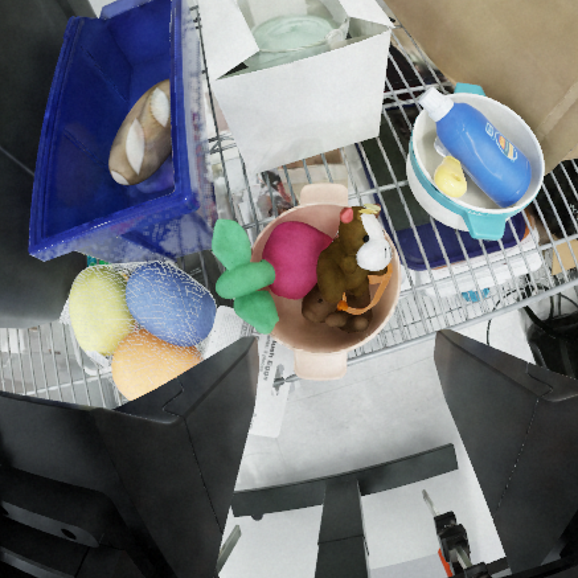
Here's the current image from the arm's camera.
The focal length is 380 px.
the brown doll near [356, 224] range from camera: 25 centimeters
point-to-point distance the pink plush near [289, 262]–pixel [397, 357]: 82 centimeters
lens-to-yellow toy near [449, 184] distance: 25 centimeters
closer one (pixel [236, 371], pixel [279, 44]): Pixel [236, 371]
